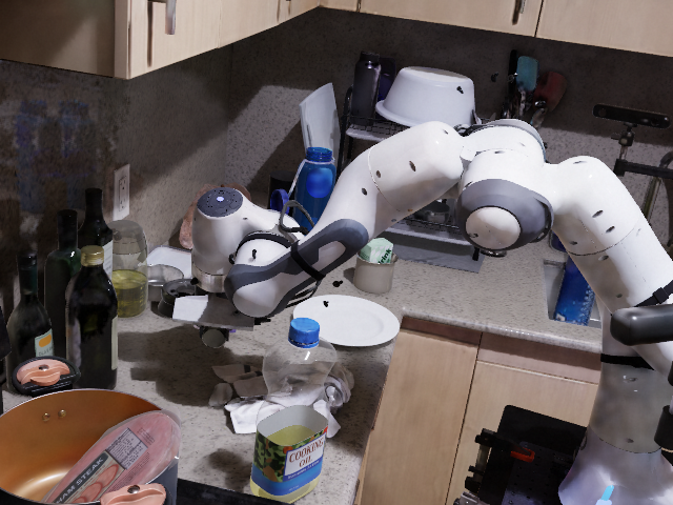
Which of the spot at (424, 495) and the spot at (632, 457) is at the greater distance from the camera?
The spot at (424, 495)

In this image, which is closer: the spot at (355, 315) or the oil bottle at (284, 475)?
The oil bottle at (284, 475)

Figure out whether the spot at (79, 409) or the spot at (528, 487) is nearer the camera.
The spot at (79, 409)

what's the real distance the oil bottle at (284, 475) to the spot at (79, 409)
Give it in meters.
~0.29m

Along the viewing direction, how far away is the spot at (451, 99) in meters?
~1.99m

